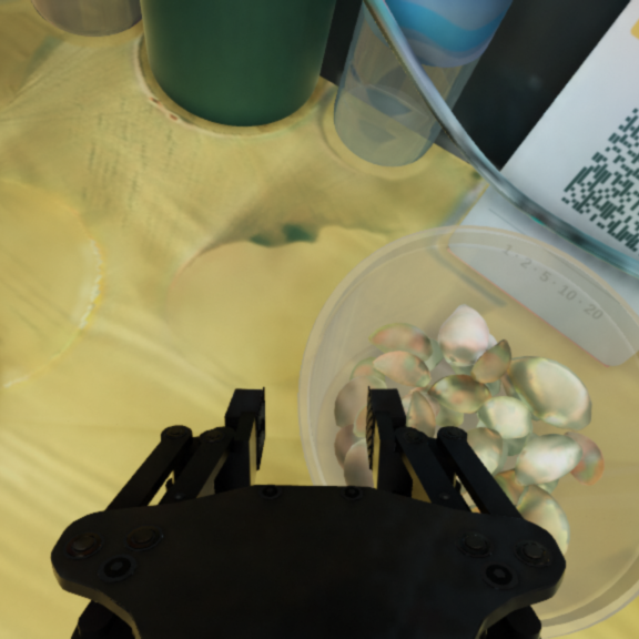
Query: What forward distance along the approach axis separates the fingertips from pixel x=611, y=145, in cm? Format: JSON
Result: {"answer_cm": 11.0}
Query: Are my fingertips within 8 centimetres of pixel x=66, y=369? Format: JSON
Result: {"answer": false}
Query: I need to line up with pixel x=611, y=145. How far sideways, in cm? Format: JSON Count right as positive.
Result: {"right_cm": 12.9}
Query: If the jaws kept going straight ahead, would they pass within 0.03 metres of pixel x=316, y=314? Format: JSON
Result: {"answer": true}
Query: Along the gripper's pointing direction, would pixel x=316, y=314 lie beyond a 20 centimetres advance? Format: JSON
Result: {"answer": false}
